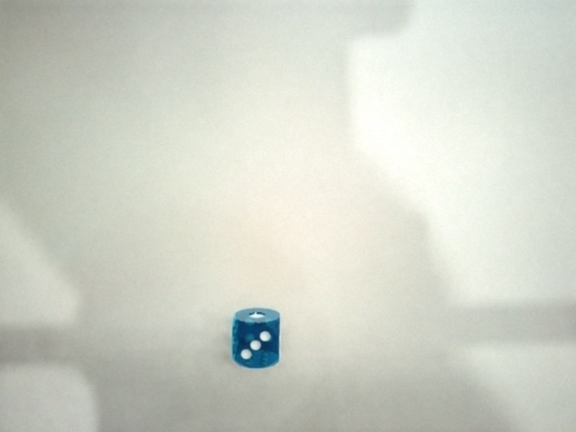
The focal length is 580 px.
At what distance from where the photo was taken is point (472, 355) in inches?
6.11

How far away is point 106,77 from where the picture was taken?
14.6 centimetres

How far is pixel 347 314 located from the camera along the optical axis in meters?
0.154

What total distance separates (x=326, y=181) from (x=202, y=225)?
0.034 m

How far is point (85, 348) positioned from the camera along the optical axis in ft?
0.512

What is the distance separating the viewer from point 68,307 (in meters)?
0.154

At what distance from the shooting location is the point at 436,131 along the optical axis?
0.147 m

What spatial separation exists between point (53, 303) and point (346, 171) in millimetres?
86

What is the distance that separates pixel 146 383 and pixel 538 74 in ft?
0.429

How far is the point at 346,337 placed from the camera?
155 millimetres

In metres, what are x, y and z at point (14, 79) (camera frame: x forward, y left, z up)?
(0.146, 0.069, 0.035)

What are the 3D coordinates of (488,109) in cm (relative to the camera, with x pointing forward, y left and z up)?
(14.6, -5.1, 2.7)

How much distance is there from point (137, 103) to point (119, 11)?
0.074 feet

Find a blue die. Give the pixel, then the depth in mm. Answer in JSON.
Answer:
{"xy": [253, 328], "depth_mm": 142}

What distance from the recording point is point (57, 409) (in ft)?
0.521
